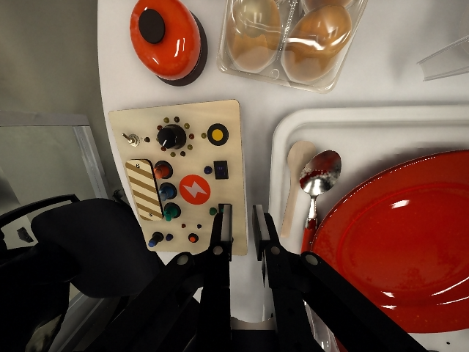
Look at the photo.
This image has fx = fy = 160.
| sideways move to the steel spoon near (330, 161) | 0.094 m right |
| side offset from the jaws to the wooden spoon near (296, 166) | 0.067 m right |
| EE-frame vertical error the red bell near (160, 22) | 0.139 m up |
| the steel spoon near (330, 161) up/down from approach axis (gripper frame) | 0.024 m up |
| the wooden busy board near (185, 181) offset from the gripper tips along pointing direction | 0.062 m |
